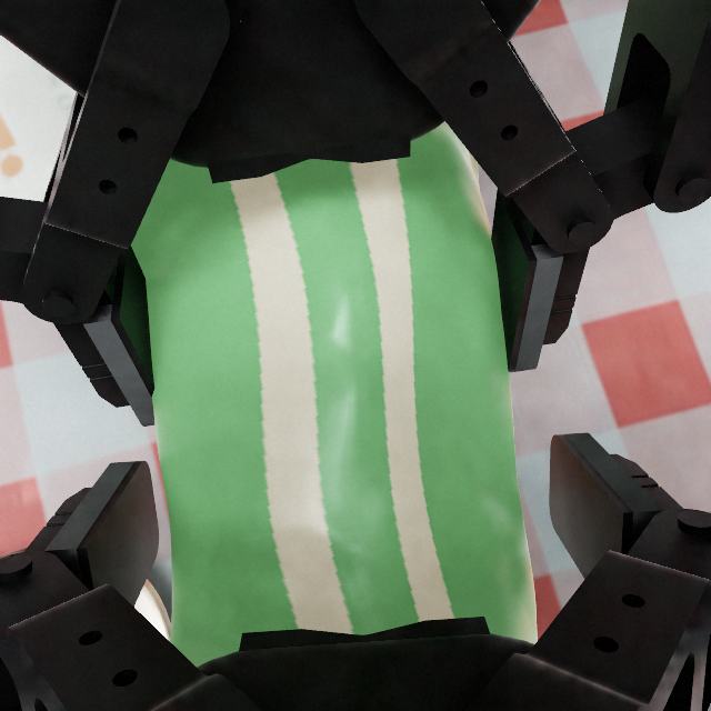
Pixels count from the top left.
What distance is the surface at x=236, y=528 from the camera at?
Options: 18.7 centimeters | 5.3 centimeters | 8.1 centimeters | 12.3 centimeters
12.3 centimeters

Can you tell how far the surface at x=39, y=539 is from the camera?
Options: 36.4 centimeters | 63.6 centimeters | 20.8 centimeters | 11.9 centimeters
11.9 centimeters

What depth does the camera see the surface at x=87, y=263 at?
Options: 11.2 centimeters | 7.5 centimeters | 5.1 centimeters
11.2 centimeters

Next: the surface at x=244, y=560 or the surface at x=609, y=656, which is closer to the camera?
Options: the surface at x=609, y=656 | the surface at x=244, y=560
the surface at x=609, y=656

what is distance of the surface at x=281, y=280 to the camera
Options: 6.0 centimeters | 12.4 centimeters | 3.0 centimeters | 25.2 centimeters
12.4 centimeters

